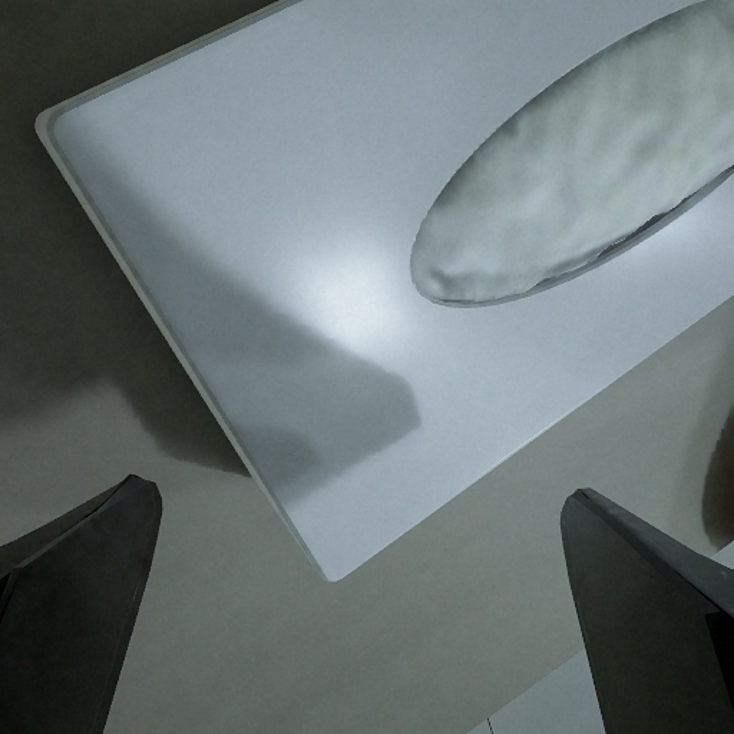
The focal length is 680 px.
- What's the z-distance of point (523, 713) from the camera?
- 1.685 metres
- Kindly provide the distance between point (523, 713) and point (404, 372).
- 1.786 metres
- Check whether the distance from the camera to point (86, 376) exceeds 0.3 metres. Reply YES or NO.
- NO
